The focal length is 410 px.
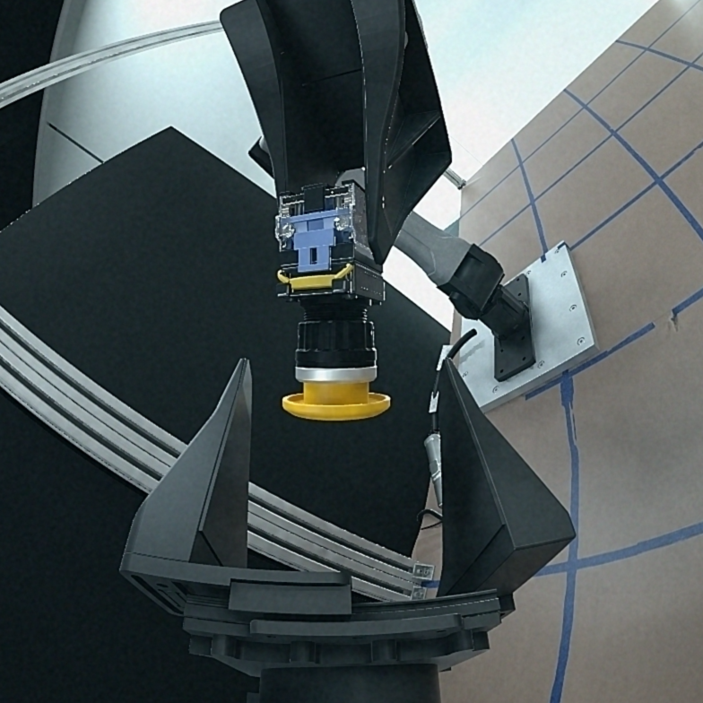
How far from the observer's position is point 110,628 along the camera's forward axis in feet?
1.821

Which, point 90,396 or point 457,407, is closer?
point 457,407

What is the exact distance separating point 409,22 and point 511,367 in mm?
489

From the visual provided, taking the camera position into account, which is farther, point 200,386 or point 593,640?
point 200,386

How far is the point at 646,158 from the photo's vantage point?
0.510 meters

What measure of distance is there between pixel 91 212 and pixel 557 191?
116.7 centimetres

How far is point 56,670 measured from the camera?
1.465ft

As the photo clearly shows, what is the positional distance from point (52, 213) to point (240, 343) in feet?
2.115

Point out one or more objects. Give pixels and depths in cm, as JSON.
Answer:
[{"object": "yellow button", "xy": [325, 257], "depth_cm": 12.9}]

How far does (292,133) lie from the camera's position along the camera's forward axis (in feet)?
0.482

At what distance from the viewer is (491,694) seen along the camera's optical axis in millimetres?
287

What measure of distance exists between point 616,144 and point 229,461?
0.839 meters

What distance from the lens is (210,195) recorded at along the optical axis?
1.258 meters

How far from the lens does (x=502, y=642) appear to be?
324 mm

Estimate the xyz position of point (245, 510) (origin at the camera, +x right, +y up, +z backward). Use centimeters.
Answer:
(-3.9, -6.1, -14.5)

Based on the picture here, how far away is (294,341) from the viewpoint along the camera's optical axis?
1.180 metres

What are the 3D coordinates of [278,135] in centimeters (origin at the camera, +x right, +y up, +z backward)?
(-2.8, 8.3, -14.2)

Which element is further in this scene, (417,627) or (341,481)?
(341,481)
